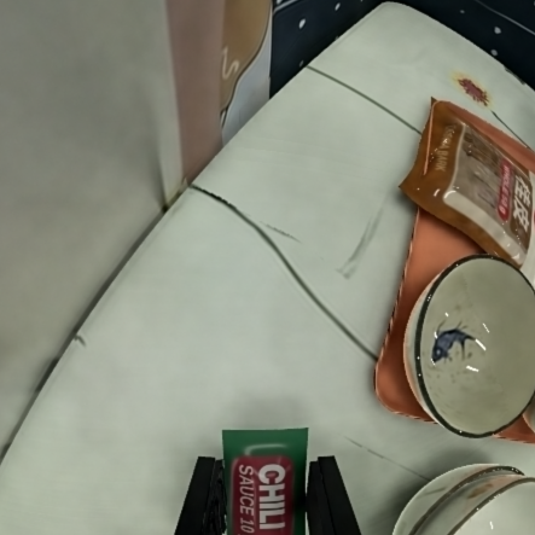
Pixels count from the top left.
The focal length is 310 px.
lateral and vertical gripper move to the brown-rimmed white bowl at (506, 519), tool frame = right: 18.0 centimetres, then down: 10.6 centimetres
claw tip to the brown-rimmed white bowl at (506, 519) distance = 20.9 centimetres
